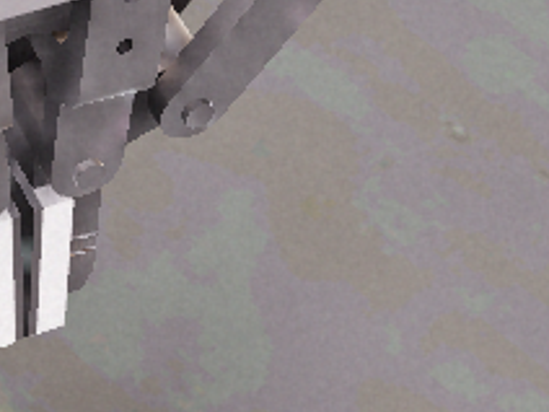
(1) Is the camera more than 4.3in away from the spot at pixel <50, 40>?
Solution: Yes.
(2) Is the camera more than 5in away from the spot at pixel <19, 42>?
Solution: Yes.
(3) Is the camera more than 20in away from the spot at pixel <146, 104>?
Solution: No.
